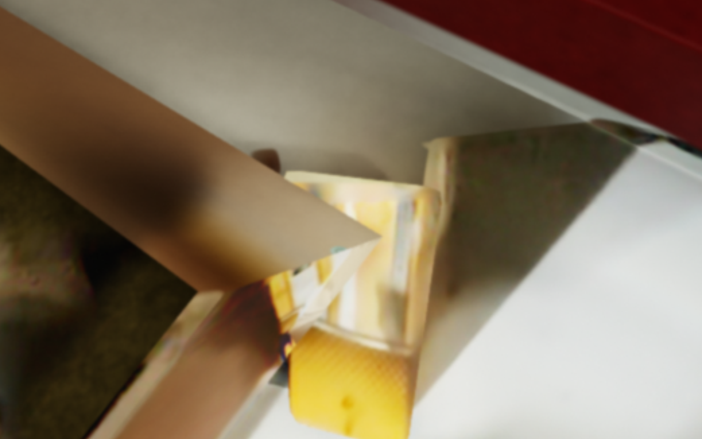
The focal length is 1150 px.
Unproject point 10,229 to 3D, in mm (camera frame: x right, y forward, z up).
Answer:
(-171, 578, -5)

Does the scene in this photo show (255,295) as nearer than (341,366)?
Yes

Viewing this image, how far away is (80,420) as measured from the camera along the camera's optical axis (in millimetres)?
532

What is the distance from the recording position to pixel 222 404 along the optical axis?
0.551m

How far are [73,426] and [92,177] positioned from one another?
115 mm

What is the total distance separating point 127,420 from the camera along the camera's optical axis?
48.1cm

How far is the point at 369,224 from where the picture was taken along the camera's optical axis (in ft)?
2.029

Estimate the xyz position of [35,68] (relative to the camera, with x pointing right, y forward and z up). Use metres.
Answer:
(-0.172, 0.630, 0.083)

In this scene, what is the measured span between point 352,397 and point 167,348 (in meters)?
0.121

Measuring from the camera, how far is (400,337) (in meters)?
0.590

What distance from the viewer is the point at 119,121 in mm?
610

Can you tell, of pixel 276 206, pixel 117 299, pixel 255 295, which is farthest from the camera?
pixel 276 206

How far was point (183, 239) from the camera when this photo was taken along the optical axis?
1.715 ft

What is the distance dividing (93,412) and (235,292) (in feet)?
0.307

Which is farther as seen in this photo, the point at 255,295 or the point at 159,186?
the point at 159,186

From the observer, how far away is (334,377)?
0.580 m

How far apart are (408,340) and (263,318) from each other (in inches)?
3.42
